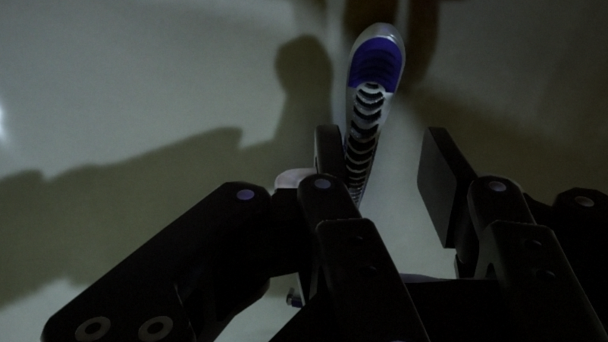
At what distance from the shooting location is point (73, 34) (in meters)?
0.155

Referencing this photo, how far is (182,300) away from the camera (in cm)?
9.7

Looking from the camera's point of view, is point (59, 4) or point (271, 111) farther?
point (271, 111)

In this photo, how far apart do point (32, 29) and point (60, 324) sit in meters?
0.103

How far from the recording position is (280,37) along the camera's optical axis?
167 millimetres

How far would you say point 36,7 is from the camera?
0.477 ft

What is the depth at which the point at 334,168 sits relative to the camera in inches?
5.44

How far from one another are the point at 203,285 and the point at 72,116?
0.337 ft

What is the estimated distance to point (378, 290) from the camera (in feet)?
0.279

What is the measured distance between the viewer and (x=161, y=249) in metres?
0.100

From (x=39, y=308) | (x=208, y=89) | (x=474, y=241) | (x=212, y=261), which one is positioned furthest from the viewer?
(x=39, y=308)

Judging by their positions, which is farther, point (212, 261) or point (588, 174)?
point (588, 174)

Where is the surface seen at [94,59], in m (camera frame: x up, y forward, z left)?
(0.035, 0.164, 0.066)

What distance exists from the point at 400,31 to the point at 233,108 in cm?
6.3

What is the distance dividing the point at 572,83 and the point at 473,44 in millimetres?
38

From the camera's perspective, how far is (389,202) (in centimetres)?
21.5

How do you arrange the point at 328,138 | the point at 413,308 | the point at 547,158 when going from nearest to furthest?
the point at 413,308 → the point at 328,138 → the point at 547,158

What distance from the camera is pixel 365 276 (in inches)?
3.45

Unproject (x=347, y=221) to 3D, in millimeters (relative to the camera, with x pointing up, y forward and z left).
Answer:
(-10, 103, -8)

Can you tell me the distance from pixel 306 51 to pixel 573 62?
0.086 m

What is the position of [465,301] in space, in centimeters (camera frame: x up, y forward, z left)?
(-2.3, 9.5, -2.9)

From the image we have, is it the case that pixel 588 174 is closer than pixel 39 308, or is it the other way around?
pixel 588 174

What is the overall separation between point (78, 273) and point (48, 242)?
0.022 meters
